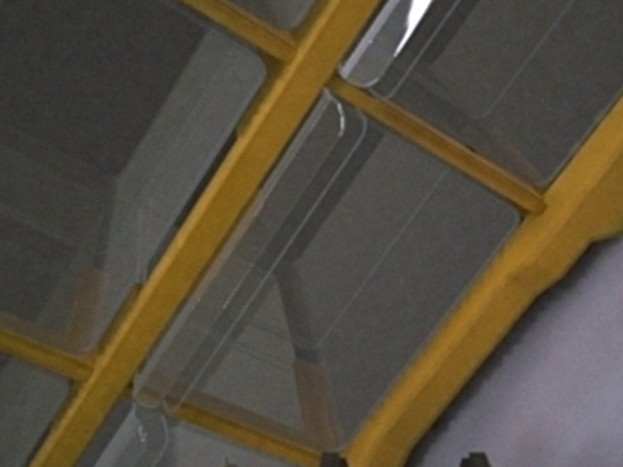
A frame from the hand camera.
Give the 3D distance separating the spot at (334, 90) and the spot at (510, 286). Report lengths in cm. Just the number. 8.8
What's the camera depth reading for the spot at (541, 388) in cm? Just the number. 26.2
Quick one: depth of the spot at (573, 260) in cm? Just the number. 26.1
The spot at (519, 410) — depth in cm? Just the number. 26.7
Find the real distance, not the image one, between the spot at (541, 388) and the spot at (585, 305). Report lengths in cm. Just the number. 3.0
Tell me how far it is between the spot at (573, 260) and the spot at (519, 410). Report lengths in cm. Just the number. 5.2
